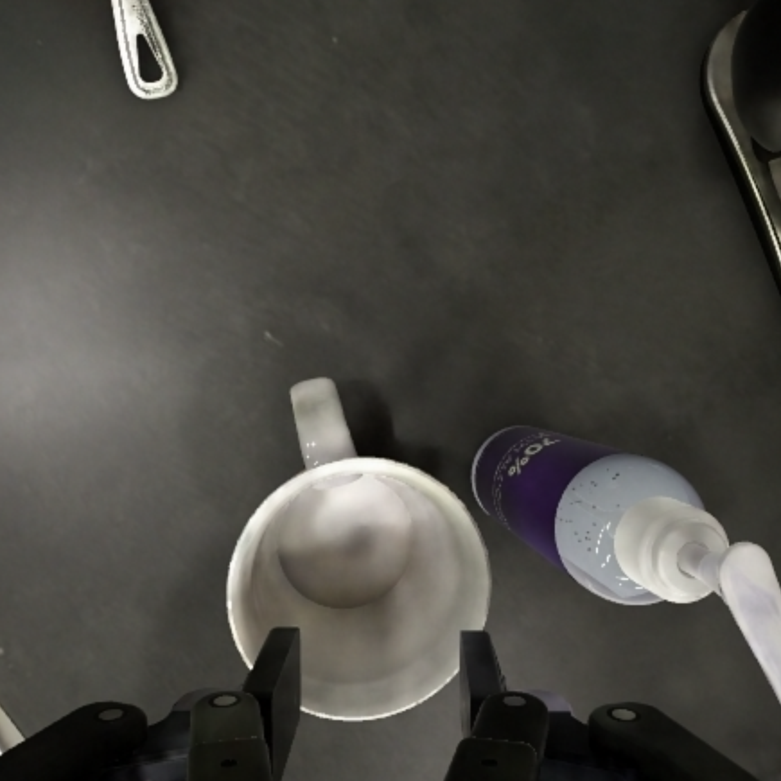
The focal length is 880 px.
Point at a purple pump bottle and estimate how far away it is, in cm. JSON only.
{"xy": [636, 510], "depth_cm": 25.4}
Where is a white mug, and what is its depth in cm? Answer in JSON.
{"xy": [383, 625], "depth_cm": 37.6}
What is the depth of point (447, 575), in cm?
35.1
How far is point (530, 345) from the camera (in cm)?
41.4
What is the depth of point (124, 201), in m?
0.386
